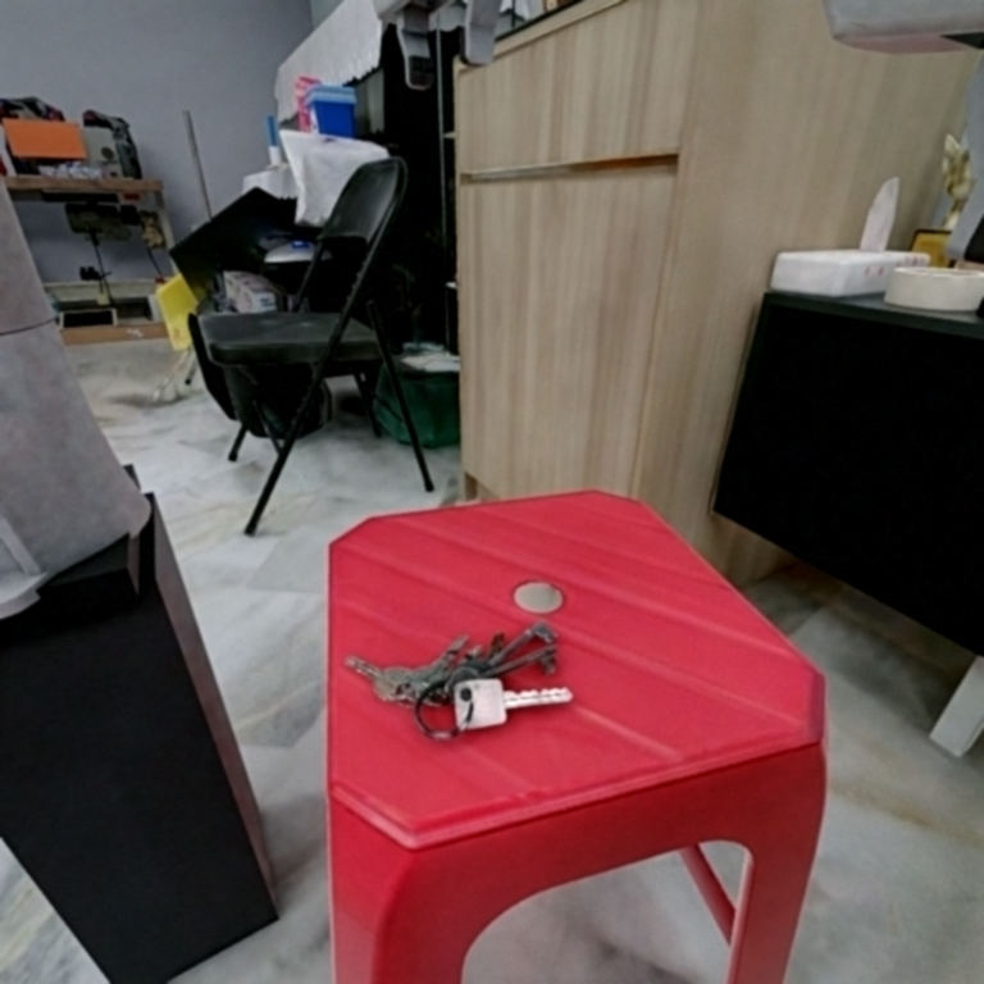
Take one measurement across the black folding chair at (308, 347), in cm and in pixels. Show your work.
Actual span ~ 36.2 cm
Edge pixels: (208, 356), (387, 341)
Span in the image = sqrt((387 - 208)**2 + (356 - 341)**2) = 180 px
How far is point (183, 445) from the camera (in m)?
1.68
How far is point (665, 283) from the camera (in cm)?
66.0
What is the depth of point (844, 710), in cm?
81.5
